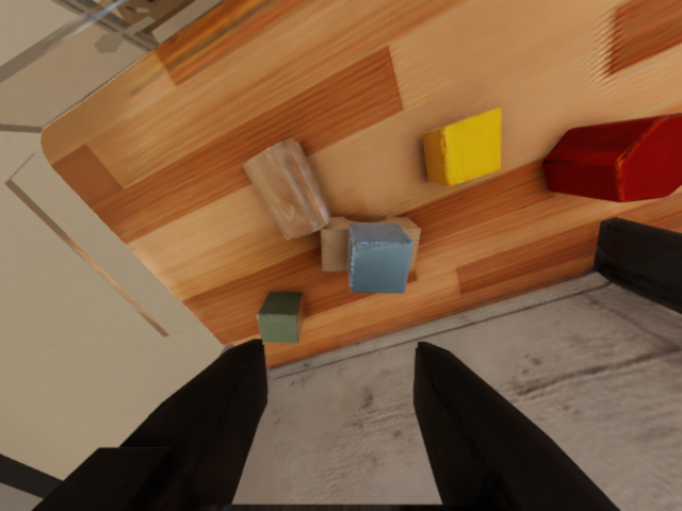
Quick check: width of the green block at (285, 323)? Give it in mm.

40 millimetres

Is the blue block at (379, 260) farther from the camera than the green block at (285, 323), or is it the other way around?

the green block

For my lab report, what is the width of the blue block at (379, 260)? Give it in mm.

30 millimetres

